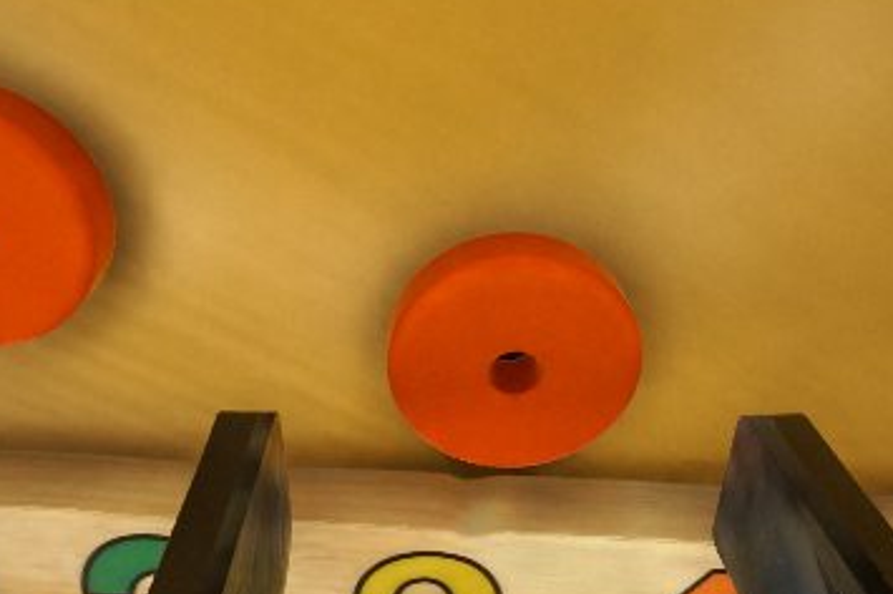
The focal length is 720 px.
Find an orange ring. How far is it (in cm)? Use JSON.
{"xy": [592, 376], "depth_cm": 10.4}
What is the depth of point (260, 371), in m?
0.117
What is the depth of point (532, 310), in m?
0.099
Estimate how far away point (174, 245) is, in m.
0.107
